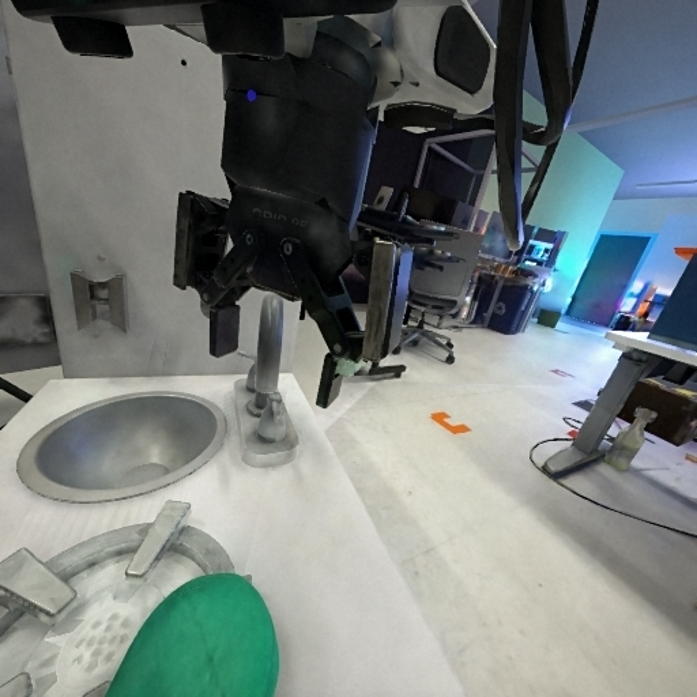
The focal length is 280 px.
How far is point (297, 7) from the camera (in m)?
0.061
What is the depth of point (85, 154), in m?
0.286
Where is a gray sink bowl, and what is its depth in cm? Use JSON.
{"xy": [151, 451], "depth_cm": 34.1}
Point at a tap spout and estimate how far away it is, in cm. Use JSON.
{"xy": [268, 368], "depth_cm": 23.0}
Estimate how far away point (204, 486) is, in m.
0.248
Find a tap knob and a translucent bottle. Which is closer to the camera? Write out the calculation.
Tap knob: at (270, 432), depth: about 28.6 cm
Translucent bottle: at (626, 445), depth: about 118.5 cm
Depths: 28.6 < 118.5
Answer: tap knob
